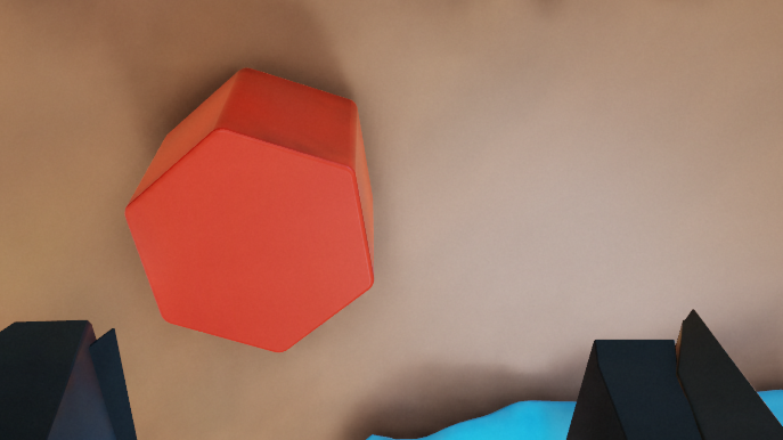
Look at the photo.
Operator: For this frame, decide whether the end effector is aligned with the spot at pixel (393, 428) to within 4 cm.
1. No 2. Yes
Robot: 1
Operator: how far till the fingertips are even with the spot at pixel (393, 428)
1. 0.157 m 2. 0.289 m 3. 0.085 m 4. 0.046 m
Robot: 4
